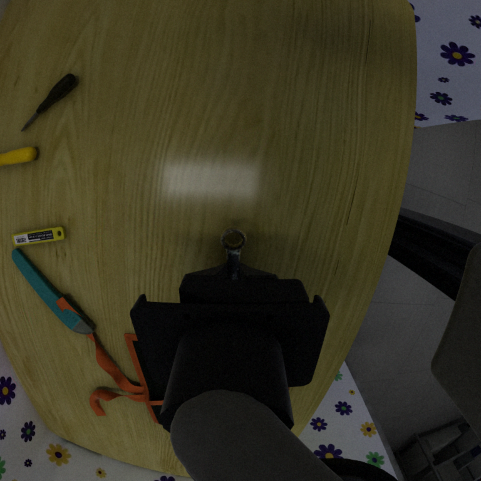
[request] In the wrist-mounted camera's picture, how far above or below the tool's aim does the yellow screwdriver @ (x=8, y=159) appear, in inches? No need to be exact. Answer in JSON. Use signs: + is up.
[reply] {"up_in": 5}
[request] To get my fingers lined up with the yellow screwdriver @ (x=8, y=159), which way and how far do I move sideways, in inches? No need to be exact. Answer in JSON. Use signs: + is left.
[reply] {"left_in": 11}
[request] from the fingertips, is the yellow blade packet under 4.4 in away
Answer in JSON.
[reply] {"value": false}
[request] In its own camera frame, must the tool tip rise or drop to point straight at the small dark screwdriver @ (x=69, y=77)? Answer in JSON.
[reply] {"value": "up"}
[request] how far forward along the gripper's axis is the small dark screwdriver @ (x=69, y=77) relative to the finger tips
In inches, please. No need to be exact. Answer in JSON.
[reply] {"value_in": 1}
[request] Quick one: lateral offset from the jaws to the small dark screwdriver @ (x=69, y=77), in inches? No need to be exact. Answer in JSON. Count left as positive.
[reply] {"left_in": 7}
